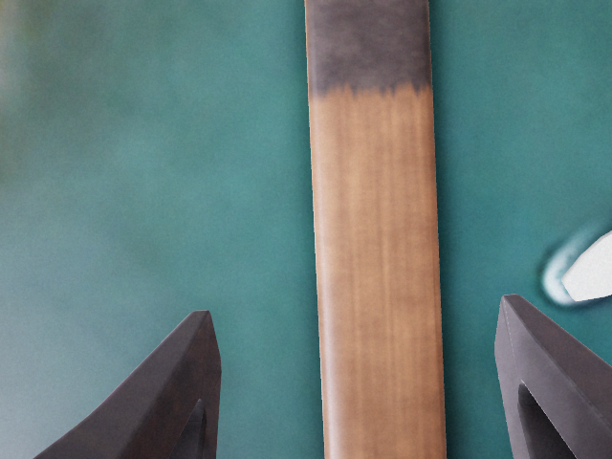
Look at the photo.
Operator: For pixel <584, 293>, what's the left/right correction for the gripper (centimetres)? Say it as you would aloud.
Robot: right by five centimetres
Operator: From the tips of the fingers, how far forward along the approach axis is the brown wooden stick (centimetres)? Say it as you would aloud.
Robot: three centimetres
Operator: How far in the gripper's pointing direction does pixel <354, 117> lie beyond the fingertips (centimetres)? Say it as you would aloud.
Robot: four centimetres
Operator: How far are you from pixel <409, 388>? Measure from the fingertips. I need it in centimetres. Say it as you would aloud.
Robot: three centimetres
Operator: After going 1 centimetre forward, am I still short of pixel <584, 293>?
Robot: yes
